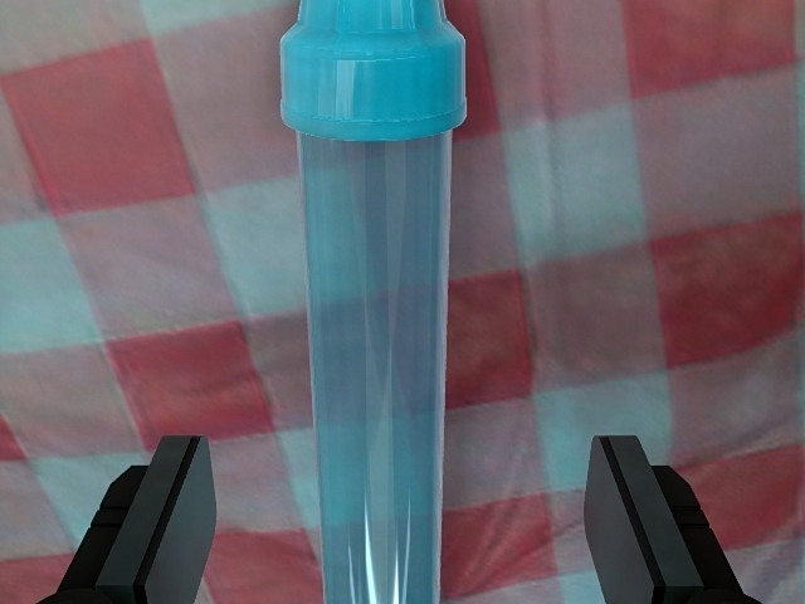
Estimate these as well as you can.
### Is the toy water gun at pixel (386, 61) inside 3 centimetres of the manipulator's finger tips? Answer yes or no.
no

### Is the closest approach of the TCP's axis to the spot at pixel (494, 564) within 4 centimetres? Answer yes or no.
no

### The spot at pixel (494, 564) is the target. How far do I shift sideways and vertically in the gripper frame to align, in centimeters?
2.4 right, then 6.2 down

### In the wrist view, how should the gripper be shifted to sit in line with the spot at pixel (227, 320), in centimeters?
3.8 left, then 1.0 up

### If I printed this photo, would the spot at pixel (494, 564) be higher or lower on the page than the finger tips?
lower

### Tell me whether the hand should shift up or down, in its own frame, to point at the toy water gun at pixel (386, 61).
up

